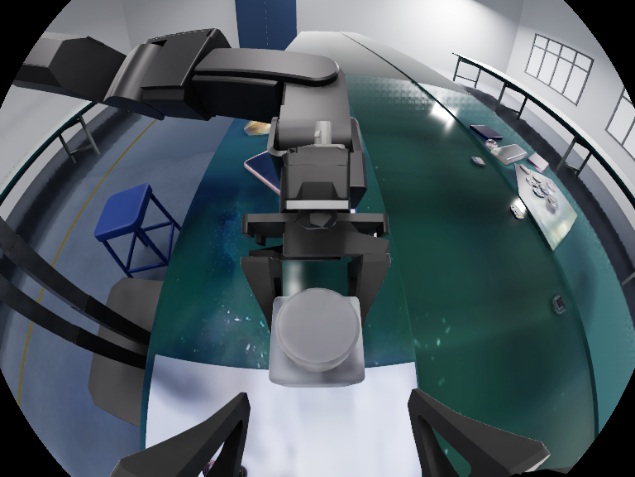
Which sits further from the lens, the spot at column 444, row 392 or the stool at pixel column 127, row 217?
The stool at pixel column 127, row 217
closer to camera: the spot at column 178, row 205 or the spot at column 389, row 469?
The spot at column 389, row 469
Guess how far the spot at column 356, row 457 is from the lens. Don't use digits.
One hundred seventy-six millimetres
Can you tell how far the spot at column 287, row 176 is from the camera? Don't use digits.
Eighty-five millimetres
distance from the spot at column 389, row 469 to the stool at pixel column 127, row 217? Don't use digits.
One thousand one hundred eight millimetres
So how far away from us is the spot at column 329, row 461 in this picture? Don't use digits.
One hundred seventy-four millimetres
